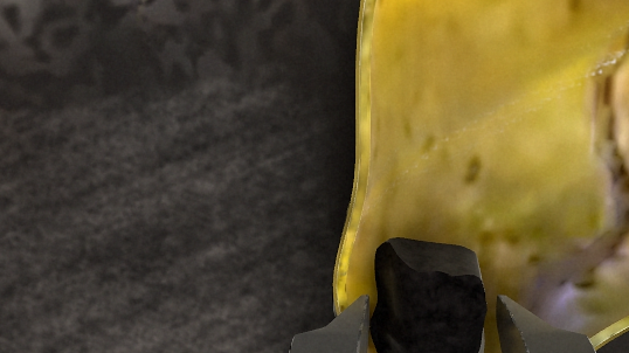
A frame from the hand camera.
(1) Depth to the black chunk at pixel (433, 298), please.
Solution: 16 cm.
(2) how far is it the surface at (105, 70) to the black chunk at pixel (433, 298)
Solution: 9 cm.
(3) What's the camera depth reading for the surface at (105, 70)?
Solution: 18 cm.
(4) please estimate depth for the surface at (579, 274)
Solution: 18 cm.
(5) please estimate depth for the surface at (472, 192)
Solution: 18 cm.
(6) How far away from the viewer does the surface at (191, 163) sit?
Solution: 19 cm.
